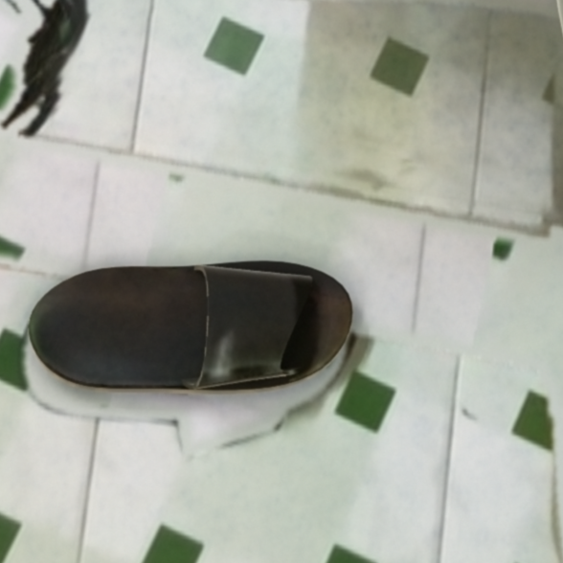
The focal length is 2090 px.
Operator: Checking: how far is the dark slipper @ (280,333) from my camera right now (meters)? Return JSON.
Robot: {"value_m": 1.82}
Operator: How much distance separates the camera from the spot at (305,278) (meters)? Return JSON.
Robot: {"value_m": 1.85}
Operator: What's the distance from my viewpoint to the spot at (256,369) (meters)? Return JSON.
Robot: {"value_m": 1.82}
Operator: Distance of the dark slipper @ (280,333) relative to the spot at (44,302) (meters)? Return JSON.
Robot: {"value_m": 0.21}
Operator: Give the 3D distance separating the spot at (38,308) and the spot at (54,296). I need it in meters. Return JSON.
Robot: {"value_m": 0.02}
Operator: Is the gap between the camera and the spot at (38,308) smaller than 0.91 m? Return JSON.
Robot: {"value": false}
